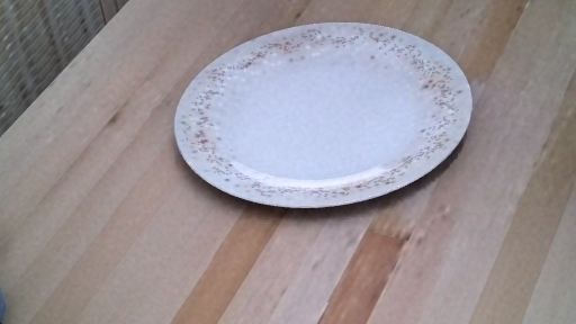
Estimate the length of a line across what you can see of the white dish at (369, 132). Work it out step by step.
Real span ≈ 25.4 cm
Opposite edges: (175, 115), (471, 115)
Span in the image = 471 - 175 = 296 px
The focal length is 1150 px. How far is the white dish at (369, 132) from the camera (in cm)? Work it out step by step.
Distance = focal length × real span / span in the image = 1150 × 25.4 / 296 = 98.7 cm
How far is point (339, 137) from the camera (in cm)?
97.7
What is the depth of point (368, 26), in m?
1.07
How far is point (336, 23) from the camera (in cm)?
108.2
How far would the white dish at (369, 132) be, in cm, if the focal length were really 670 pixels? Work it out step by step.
Distance = focal length × real span / span in the image = 670 × 25.4 / 296 = 57.5 cm
